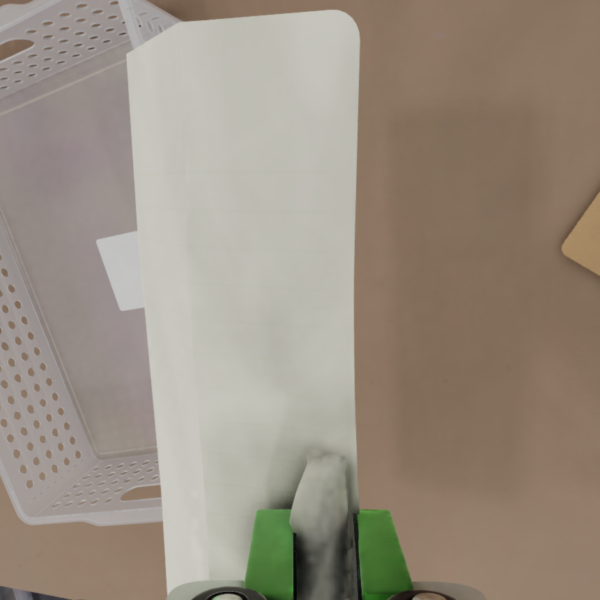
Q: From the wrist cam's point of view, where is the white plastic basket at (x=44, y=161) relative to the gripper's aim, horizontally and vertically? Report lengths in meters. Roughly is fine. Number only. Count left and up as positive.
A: (0.18, 0.14)
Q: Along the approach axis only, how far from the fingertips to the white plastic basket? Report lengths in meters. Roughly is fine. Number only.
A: 0.32
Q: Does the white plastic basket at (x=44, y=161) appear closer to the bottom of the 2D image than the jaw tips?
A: no
